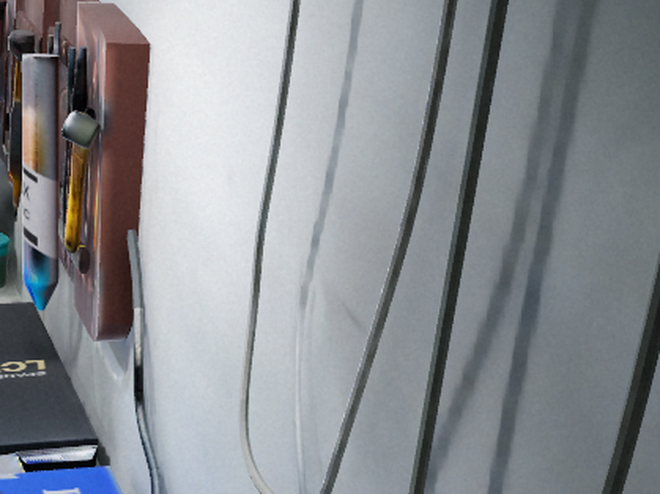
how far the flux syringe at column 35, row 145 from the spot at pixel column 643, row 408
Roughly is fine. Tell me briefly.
Around 0.48 metres.

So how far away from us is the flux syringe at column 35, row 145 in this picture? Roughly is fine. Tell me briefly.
0.68 metres, roughly.

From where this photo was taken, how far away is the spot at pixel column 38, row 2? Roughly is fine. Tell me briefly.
Looks like 0.78 metres.

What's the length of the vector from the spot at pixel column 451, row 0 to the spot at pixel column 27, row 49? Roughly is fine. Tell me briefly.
Just about 0.50 metres.

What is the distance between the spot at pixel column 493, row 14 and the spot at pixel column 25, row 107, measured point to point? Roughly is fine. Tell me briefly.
It's about 0.42 metres.

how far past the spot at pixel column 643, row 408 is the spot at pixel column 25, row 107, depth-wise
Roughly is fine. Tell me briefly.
Roughly 0.43 metres farther from the camera.

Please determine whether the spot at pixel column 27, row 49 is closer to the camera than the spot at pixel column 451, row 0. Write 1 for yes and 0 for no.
0

